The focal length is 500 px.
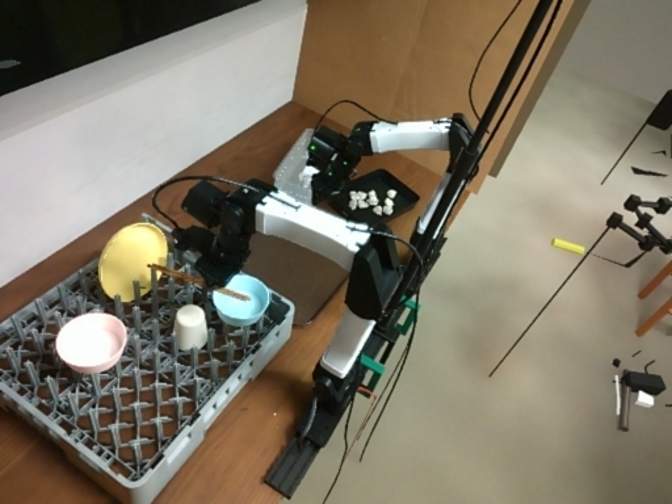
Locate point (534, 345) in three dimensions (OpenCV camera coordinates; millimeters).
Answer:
(933, 440, 2360)

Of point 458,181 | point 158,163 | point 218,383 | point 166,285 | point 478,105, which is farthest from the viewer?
point 478,105

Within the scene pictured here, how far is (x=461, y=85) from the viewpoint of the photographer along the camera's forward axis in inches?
63.65

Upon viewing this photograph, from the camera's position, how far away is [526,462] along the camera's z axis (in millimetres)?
1936

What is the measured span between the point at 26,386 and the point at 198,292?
0.397 meters

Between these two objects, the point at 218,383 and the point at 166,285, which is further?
the point at 166,285

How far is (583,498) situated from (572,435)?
25.3 centimetres

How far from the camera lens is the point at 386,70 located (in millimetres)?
1723

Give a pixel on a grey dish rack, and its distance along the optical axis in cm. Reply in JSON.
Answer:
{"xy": [146, 486], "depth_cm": 84.2}

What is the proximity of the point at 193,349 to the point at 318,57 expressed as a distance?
1.227 metres

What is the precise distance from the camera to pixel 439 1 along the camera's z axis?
1.521m

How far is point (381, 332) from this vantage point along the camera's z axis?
1.229 m

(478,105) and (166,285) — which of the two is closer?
(166,285)

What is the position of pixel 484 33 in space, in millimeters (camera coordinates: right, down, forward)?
(444, -651, 1499)

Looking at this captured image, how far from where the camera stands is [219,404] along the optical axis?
3.245 feet

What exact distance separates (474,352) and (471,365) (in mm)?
76

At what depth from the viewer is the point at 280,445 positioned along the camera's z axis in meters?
1.019

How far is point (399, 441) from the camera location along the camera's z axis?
1.890 metres

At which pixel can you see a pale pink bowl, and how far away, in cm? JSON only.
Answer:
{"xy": [85, 340], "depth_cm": 98.5}
